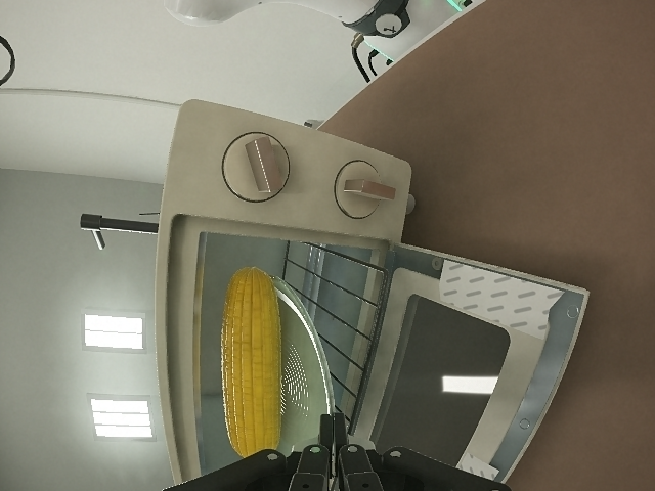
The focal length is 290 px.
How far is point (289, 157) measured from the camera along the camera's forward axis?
171 mm

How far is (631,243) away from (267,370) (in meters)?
0.26

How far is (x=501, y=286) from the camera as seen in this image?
0.14m

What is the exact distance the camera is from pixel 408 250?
213 millimetres

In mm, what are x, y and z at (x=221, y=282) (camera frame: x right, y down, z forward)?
(-134, 47, 356)

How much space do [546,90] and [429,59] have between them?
0.443 feet

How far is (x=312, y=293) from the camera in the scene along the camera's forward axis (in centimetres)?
29.6

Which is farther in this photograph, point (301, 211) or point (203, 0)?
point (203, 0)

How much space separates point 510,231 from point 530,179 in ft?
0.13

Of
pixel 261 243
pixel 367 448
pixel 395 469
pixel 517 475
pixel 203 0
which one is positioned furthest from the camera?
pixel 261 243

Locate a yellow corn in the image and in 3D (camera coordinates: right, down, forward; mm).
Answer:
(258, 319), at (-49, 53, 201)

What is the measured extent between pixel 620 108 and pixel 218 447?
18.74 inches

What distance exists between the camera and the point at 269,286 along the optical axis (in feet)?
0.70

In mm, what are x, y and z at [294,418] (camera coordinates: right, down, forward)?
(-27, 142, 212)

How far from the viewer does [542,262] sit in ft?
0.51

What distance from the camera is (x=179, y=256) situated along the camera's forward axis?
157 mm

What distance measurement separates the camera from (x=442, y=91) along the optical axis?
0.769 feet

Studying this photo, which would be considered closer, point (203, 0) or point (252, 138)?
point (252, 138)
